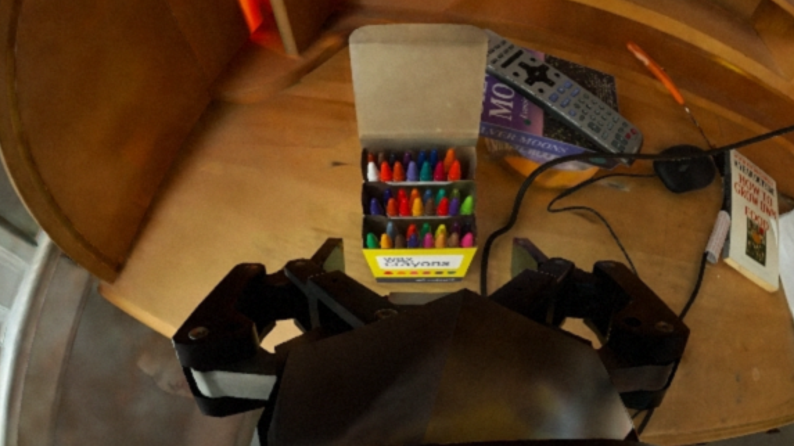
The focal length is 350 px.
Ignoring sideways offset, the white paperback book at [757, 240] is ahead of the fingertips along the approach axis by 9.1 centimeters.
The black power cord at [482, 286] lies ahead of the gripper tips, along the gripper axis, by 8.4 centimeters.
To reach the black power cord at [482, 286], the hand has to go right.
In the tool frame, the grey remote control is offset from the fingertips by 12.3 centimeters to the right, 8.5 centimeters up and 10.6 centimeters forward.
